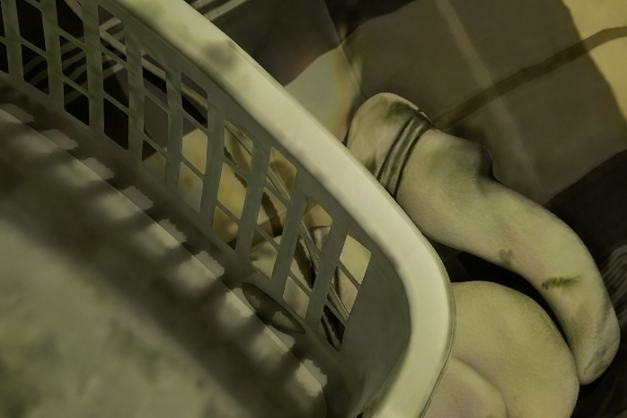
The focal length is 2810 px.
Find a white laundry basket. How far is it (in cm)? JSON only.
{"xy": [72, 244], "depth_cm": 185.2}
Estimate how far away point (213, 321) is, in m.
1.838
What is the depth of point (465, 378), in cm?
178.9
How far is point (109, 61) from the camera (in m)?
1.864
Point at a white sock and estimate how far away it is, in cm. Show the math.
Location: (437, 190)
Edge pixels: (363, 102), (618, 347)
Span in pixels = sqrt((618 - 363)^2 + (347 - 102)^2) = 354 px
Physical span: about 23.1 cm
Distance from the camera = focal length * physical span / span in pixels = 2810 * 23.1 / 354 = 183.4 cm
